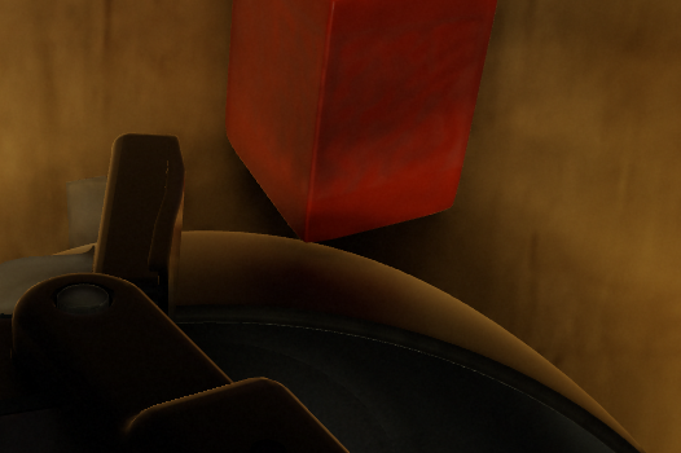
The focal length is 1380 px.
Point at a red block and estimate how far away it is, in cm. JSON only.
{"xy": [408, 60], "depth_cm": 20.3}
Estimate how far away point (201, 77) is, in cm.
23.6
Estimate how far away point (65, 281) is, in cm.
11.9
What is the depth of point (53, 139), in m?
0.240
